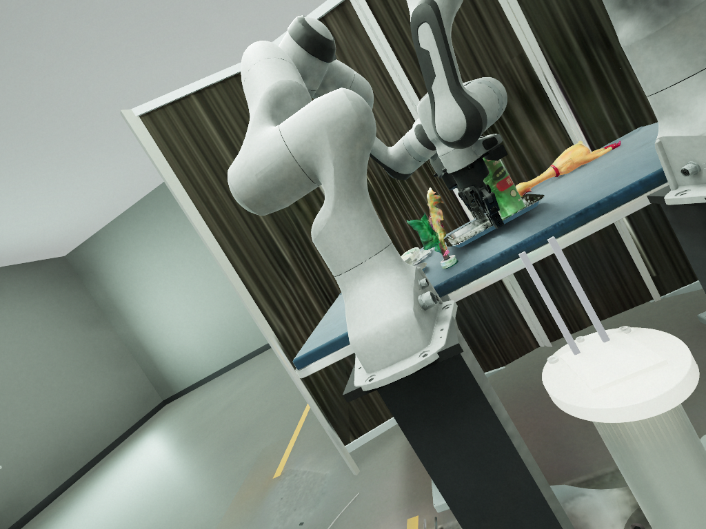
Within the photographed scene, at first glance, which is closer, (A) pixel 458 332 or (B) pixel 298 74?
(A) pixel 458 332

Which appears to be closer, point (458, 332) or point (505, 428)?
point (458, 332)

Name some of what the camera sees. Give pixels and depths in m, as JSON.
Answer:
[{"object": "metal tray", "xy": [455, 238], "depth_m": 1.024}, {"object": "yellow rubber chicken", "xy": [571, 154], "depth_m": 1.074}, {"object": "colorful toy", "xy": [427, 231], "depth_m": 0.827}]

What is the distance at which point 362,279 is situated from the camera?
0.52 metres

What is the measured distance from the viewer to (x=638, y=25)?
1.395ft

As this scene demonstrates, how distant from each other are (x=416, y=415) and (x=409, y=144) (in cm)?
70.3

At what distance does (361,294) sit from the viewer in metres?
0.51

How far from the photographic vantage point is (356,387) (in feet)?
1.53

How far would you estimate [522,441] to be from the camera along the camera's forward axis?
0.63 metres

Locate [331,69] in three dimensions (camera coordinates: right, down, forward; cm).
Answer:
(-5.0, -44.6, 79.3)

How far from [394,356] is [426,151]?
669 millimetres

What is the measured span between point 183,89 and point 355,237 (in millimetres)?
1310

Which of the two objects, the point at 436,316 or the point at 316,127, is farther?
the point at 436,316

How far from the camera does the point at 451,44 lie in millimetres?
609

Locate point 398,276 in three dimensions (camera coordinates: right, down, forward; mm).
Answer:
(66, 18, 509)

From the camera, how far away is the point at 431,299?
1.585ft

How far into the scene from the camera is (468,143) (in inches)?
26.14

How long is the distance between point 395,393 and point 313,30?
2.243 ft
